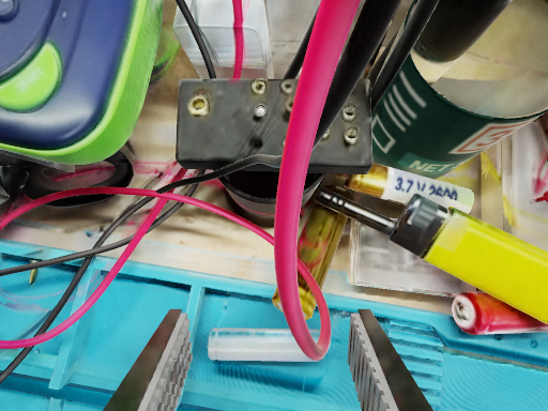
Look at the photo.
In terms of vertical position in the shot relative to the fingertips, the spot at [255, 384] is further down.
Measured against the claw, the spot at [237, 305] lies left.
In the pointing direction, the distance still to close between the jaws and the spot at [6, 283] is 3 centimeters.
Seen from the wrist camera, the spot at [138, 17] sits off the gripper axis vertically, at 11 centimeters up.
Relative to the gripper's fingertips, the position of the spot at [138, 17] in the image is higher.
